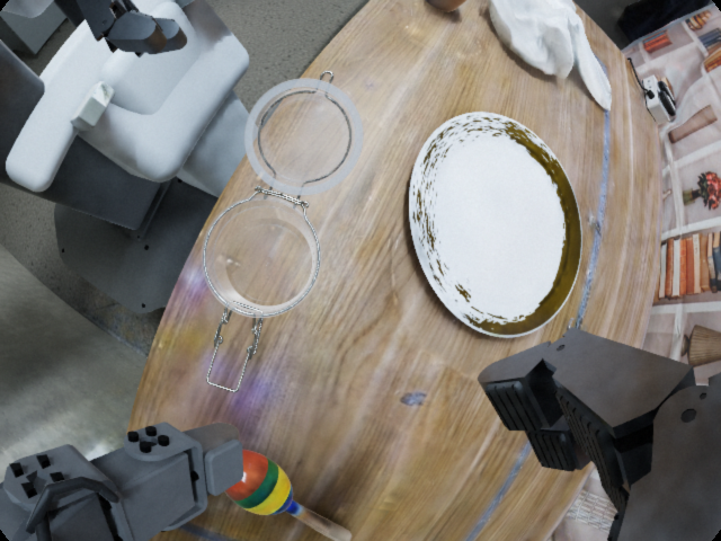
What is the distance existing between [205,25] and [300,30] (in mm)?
1083

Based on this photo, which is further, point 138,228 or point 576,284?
point 138,228

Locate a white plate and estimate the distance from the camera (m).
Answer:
(486, 229), 0.314 m

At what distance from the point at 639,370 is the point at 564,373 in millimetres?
22

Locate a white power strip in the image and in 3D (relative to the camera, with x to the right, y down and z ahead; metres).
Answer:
[652, 87], at (0.797, -0.499, 0.446)

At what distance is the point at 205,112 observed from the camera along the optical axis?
17.44 inches

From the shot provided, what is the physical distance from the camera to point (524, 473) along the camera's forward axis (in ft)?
1.082

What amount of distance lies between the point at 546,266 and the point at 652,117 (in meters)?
0.706

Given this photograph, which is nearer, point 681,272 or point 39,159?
point 39,159

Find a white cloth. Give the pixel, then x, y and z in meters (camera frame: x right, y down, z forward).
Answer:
(557, 42), at (0.291, -0.338, 0.296)

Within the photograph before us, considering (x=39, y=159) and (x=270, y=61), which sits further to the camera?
(x=270, y=61)

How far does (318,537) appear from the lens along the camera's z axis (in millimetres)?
263

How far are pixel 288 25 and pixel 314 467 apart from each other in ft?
5.482

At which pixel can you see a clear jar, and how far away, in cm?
(255, 276), 25.8 cm

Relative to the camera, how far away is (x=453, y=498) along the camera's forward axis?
302 millimetres

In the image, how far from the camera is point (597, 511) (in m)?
0.321

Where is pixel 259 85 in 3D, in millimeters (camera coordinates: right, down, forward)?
(-433, -796, 1098)

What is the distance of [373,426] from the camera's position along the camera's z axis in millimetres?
282

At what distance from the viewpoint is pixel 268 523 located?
0.251 m

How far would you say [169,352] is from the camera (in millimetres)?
240

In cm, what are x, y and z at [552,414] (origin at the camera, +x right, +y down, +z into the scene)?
(6.1, 4.5, 7.6)
